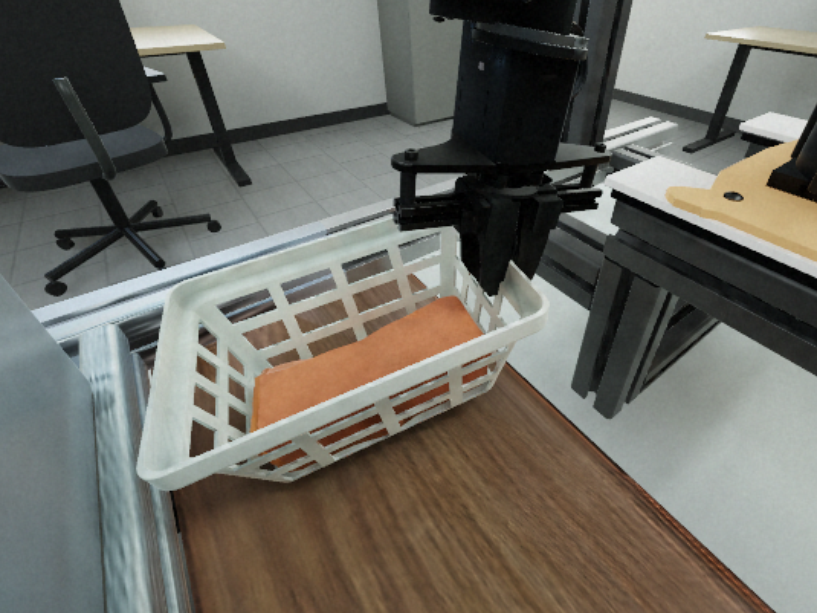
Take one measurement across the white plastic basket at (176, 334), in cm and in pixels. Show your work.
True size ≈ 15.1 cm
Edges: (146, 408), (538, 288)
Size in the image = √((538 - 146)² + (408 - 288)²) = 410 px
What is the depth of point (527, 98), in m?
0.14
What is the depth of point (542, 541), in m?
0.17
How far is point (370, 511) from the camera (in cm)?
17.9
